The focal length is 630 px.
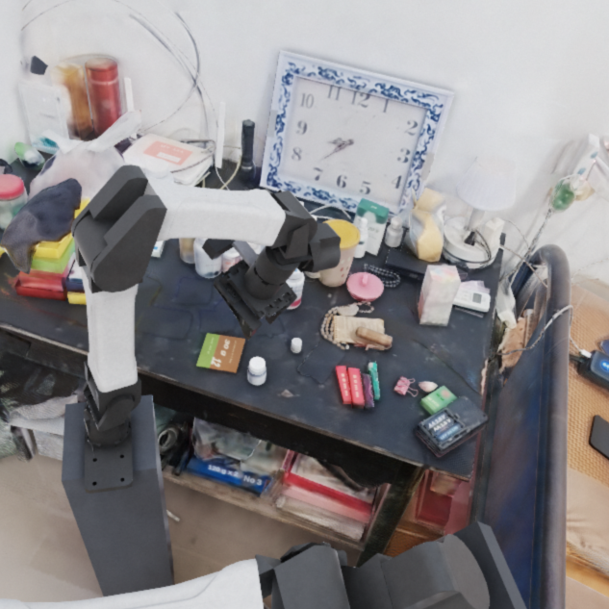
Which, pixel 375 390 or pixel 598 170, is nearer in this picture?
pixel 375 390

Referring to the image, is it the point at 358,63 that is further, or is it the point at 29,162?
the point at 29,162

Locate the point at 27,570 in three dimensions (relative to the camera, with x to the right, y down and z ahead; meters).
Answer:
(-0.666, 0.641, 1.505)

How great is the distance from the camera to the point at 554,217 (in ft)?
4.650

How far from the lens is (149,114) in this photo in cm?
157.0

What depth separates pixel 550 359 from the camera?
1024 mm

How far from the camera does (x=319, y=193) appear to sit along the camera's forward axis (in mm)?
1470

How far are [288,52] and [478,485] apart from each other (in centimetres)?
97.7

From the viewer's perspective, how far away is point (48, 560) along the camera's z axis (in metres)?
1.527

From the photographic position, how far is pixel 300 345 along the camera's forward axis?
1.147 metres

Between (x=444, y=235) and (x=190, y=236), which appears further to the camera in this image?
(x=444, y=235)

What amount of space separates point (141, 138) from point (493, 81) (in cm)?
82.3

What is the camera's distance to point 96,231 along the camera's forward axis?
28.64 inches

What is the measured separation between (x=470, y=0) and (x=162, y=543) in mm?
1166

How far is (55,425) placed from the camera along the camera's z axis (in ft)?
4.942

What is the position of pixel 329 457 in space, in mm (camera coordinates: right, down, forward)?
(48, 292, 1195)

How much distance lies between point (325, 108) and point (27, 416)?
999mm
